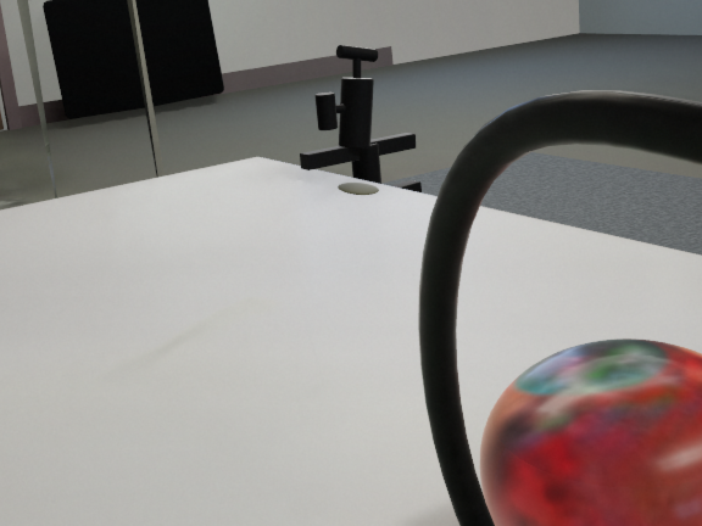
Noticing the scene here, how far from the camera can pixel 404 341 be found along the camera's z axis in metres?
0.350

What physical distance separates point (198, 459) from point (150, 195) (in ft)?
1.154

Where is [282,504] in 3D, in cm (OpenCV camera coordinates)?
(-1.7, 5.8, 25.3)

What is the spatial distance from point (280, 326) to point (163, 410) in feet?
0.236

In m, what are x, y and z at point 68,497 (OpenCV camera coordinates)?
(-0.072, 0.060, 0.266)

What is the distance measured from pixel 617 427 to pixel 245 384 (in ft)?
0.548

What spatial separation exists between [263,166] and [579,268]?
30.2 cm

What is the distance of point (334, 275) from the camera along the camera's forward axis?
0.427 metres

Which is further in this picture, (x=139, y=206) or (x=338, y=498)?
(x=139, y=206)

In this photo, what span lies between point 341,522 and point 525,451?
0.238 ft

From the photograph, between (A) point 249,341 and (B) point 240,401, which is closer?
(B) point 240,401

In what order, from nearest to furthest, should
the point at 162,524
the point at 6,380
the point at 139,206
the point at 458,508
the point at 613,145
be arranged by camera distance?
the point at 613,145 < the point at 458,508 < the point at 162,524 < the point at 6,380 < the point at 139,206

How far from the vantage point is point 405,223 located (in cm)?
49.7

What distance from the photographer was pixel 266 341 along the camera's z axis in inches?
14.23

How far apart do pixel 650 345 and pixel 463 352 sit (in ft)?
0.428

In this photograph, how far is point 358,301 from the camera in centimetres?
39.4

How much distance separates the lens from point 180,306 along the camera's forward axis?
407mm

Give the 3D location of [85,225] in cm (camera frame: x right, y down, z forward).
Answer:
(-14.0, -2.0, 55.2)

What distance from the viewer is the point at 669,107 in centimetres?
7.0

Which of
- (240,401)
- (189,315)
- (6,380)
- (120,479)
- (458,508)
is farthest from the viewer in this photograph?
(189,315)

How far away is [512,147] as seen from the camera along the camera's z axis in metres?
0.084

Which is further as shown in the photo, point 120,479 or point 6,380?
point 6,380

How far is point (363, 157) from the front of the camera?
2.058 feet
